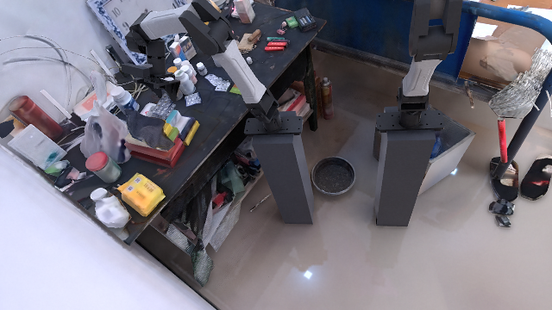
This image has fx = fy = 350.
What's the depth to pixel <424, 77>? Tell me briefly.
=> 88.3 cm or so.
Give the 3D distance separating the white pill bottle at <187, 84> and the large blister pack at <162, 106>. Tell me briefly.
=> They're about 17.6 cm apart.
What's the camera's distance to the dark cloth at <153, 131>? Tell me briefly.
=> Roughly 107.5 cm from the viewpoint.
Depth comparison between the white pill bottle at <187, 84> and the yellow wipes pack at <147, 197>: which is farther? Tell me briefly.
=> The white pill bottle is deeper.
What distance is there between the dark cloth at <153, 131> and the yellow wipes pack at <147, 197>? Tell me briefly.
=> Roughly 20.8 cm.
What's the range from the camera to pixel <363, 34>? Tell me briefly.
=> Looks like 150.0 cm.
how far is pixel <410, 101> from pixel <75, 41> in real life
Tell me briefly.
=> Just about 125.0 cm.
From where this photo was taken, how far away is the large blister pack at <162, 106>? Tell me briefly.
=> 118.9 cm from the camera.
